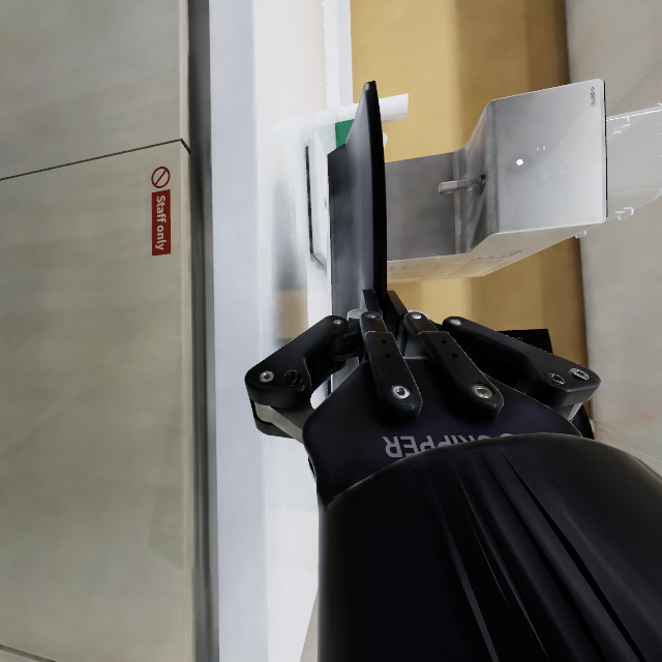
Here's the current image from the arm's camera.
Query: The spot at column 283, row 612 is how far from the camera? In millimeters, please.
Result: ~228 millimeters
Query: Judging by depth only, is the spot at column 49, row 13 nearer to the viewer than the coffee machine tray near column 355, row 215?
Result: no
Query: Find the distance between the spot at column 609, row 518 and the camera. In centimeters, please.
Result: ~2.9 centimeters
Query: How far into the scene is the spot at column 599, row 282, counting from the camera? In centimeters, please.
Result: ~63.5 centimeters
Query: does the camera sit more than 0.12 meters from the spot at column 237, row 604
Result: yes
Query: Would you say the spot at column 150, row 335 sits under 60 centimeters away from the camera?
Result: yes
